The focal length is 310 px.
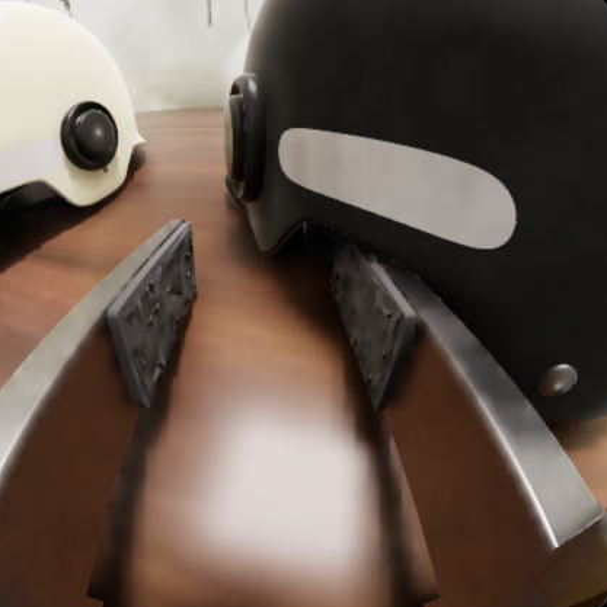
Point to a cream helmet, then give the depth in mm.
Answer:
(25, 82), 68 mm

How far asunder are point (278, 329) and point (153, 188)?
4.98 inches

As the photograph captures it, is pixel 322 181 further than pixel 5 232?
No

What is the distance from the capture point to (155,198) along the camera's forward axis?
0.469ft

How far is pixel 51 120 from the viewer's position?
89 millimetres

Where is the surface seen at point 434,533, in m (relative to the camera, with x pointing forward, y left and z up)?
(0.032, -0.019, -0.032)

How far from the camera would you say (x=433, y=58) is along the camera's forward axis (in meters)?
0.038

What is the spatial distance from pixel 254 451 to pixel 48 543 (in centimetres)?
4.7

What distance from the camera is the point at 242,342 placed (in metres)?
0.082

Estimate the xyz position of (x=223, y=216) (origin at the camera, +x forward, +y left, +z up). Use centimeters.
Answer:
(13.1, 3.6, 4.0)

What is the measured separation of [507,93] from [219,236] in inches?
4.29

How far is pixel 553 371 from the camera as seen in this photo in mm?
49

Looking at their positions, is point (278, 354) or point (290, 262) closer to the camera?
point (278, 354)

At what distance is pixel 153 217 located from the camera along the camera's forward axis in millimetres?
128

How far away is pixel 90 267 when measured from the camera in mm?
99

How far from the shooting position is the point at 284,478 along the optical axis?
2.25 inches

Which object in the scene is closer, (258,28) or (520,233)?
(520,233)

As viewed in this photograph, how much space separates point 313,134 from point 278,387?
60 mm
